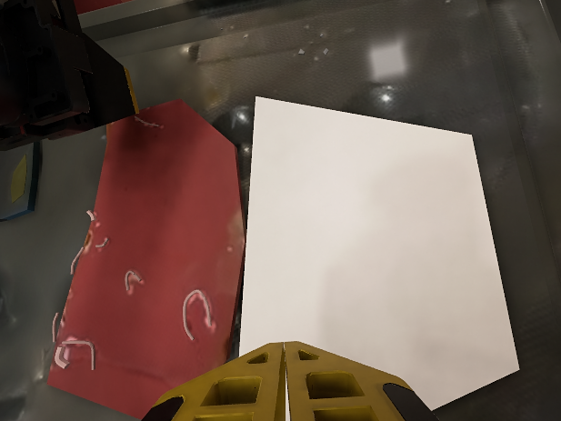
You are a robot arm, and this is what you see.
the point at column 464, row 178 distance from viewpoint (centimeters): 16.9
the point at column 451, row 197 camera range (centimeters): 16.8
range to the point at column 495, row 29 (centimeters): 21.0
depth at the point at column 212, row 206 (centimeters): 20.7
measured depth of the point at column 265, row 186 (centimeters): 20.0
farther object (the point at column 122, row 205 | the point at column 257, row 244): point at column 122, row 205
